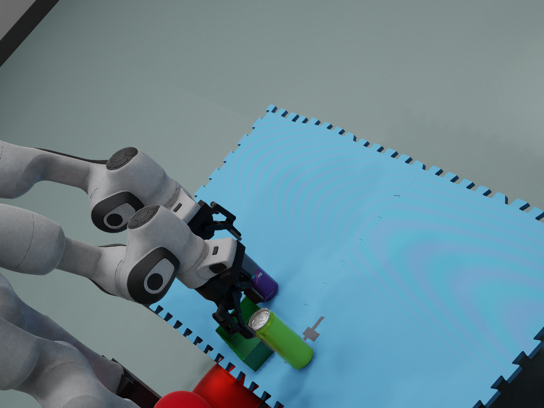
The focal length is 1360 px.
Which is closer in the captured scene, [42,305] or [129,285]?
[129,285]

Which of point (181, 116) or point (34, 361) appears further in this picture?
point (181, 116)

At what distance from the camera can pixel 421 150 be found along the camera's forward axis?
3668mm

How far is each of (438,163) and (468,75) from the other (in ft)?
1.03

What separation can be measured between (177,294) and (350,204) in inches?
20.13

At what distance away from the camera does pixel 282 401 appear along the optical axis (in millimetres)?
2710

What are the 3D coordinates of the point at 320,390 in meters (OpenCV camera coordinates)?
(0.094, 0.365, 2.655)

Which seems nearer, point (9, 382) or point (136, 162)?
point (9, 382)

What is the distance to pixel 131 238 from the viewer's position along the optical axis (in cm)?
250.0

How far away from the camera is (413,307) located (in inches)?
103.50

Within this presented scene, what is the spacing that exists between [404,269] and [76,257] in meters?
0.66

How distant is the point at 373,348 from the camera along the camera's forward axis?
2.63m

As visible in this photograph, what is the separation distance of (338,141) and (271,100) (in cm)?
119.9

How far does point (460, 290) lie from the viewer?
2.57 m

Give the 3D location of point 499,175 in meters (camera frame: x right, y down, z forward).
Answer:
(0.567, -0.072, 3.385)

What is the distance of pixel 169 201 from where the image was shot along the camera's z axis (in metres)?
2.77

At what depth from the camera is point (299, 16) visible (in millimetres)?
4608
